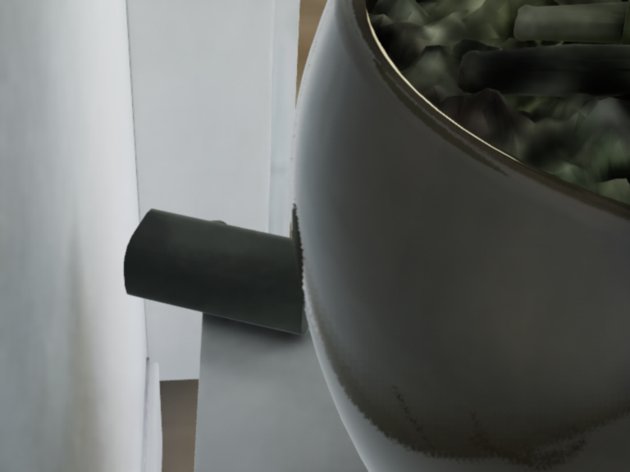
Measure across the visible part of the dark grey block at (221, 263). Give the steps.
Real size ≈ 4.3 cm
Opposite edges: (210, 314), (231, 225)
Apparent size = √((231 − 210)² + (314 − 225)²) = 91 px
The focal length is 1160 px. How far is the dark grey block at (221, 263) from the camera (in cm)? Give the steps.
Depth = focal length × real size / apparent size = 1160 × 4.3 / 91 = 54.8 cm
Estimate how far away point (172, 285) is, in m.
0.53
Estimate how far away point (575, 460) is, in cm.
27.4
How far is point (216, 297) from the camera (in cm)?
53.1
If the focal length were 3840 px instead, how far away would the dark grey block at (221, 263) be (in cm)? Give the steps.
Depth = focal length × real size / apparent size = 3840 × 4.3 / 91 = 181.5 cm
